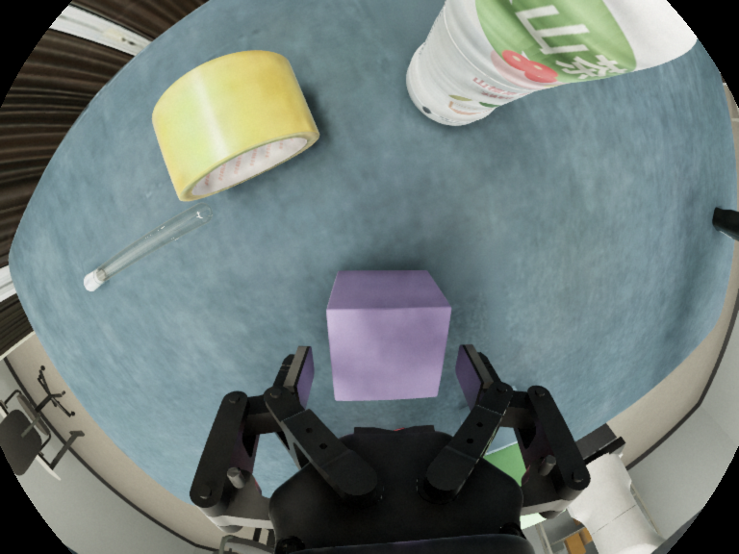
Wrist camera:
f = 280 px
checking depth order, the purple cube located at [386, 314] or pixel [404, 281] nearer the camera?
the purple cube located at [386, 314]

Can you see whether the clear glass test tube located at [128, 257] or pixel [290, 445] is farther from the camera?
the clear glass test tube located at [128, 257]

Please compare pixel [558, 375] and pixel [258, 399] and say which is nearer to the camera.
pixel [258, 399]

camera to the yellow tape roll located at [224, 98] distance pls
I need it in cm. A rough figure will do.
9 centimeters

pixel [182, 256] vs pixel [447, 48], which is further away
pixel [182, 256]

Taking 18 centimeters as the threshold, is pixel [191, 324] beyond it from the camera? (Y/N)
Y

Distance of pixel [447, 48] relative to the clear glass test tube located at [128, 257] in cm? A rough figure will do.
28 centimeters

I'd like to know the distance between the purple cube located at [386, 314] and the yellow tape roll located at [224, 98]. I need it in cm. A rough figure will do.
14 centimeters

